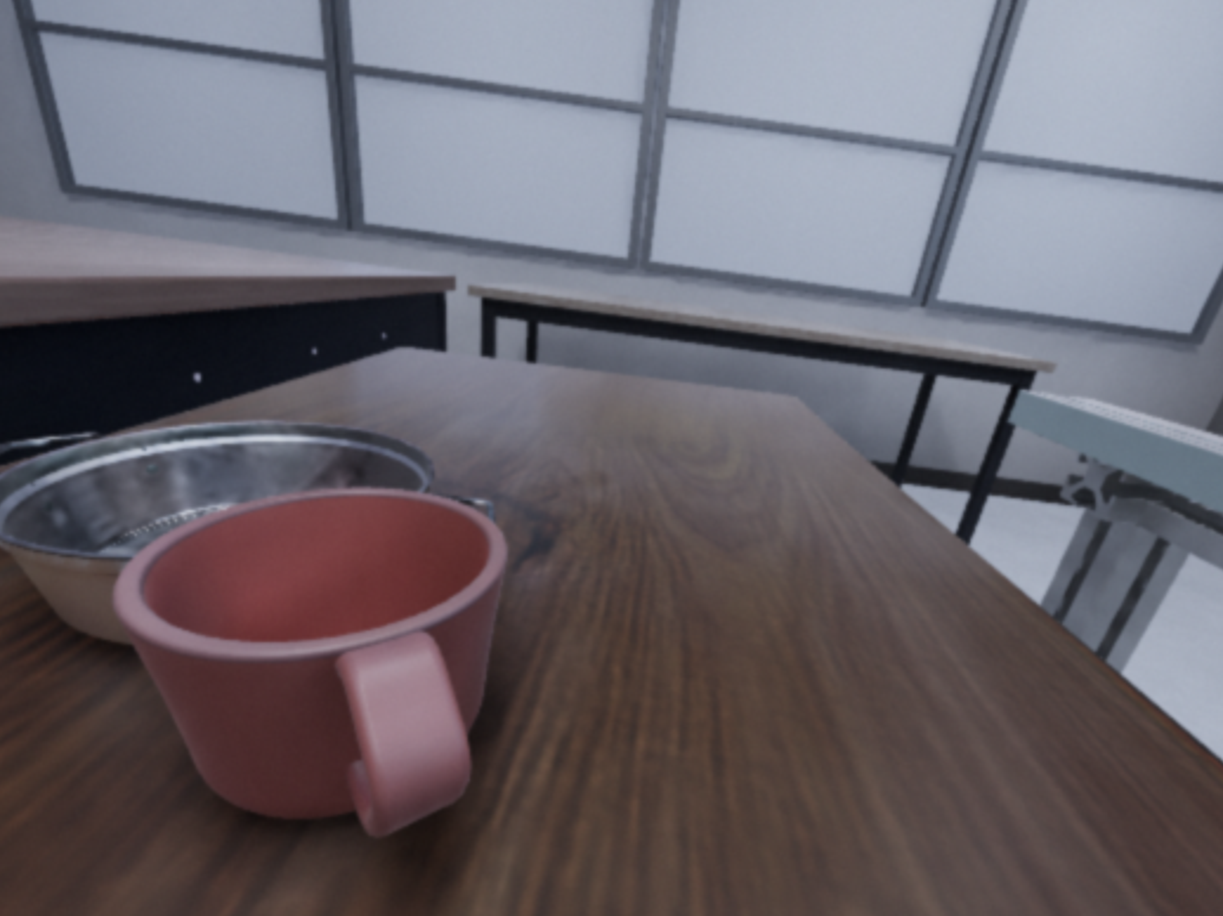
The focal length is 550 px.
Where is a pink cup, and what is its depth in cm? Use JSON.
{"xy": [352, 600], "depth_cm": 12.9}
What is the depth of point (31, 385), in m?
0.373
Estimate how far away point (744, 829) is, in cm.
10.5
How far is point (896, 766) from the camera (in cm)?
12.4
